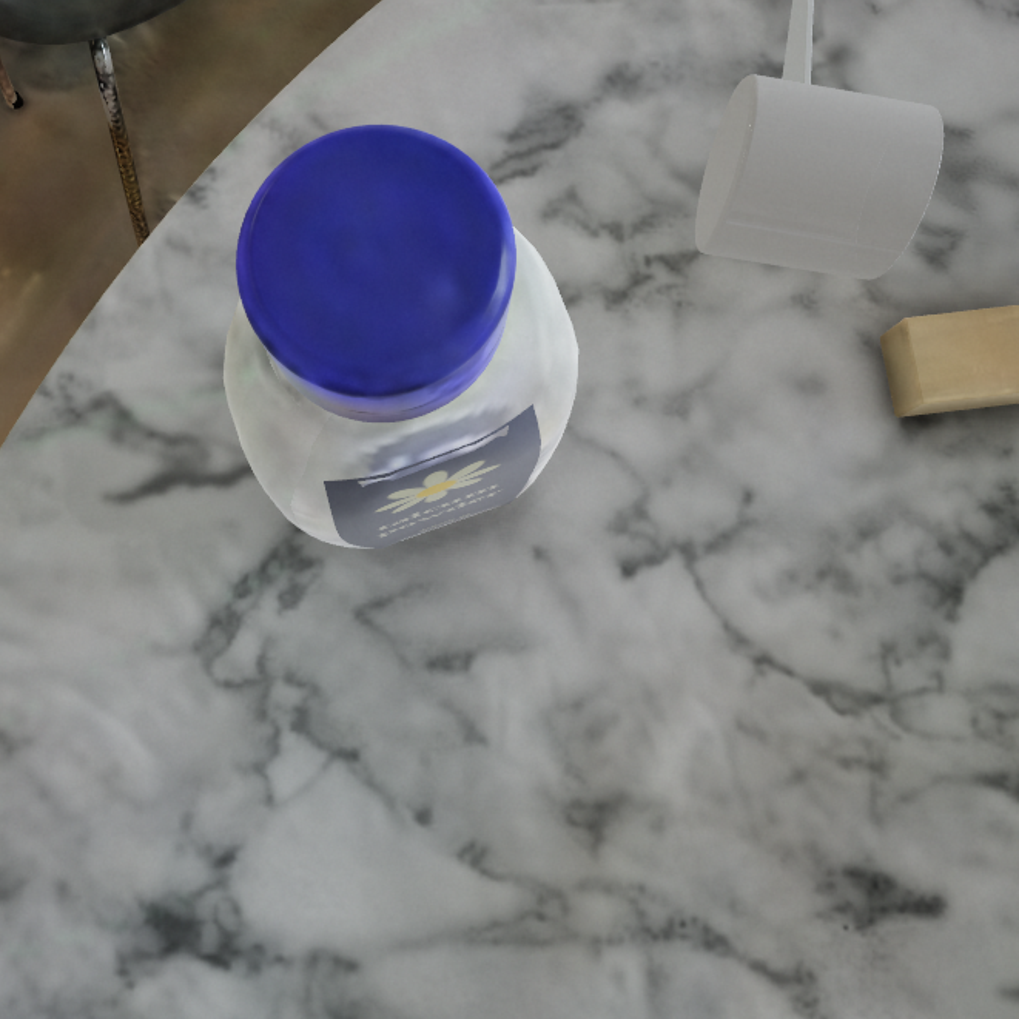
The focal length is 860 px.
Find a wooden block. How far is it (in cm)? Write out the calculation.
Location: (934, 373)
Endpoints: (948, 312), (959, 409)
Size in the image = √((959 - 948)² + (409 - 312)²) = 98 px
Actual size ≈ 2.7 cm
Distance = focal length · actual size / size in the image = 860 · 2.7 / 98 = 23.7 cm
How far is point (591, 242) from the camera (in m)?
0.26
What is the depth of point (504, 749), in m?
0.24
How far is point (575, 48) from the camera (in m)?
0.27
